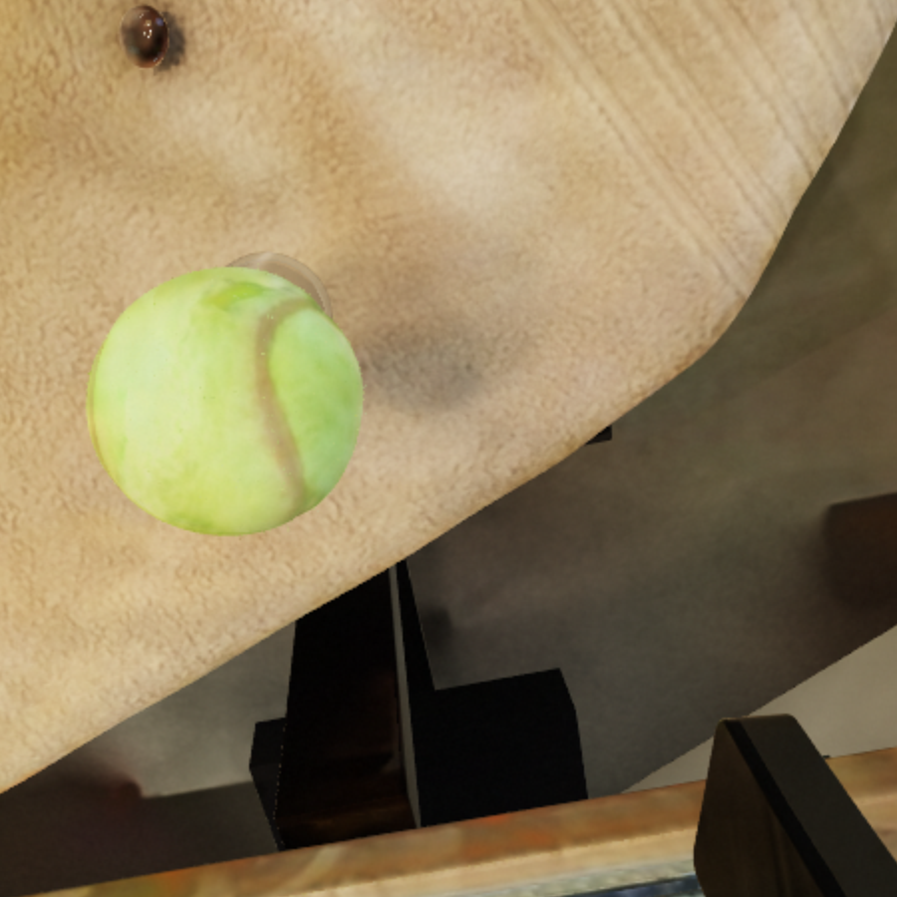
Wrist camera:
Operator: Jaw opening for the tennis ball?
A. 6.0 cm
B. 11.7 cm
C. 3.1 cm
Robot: A
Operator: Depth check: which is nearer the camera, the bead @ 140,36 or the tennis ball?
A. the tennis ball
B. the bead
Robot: A
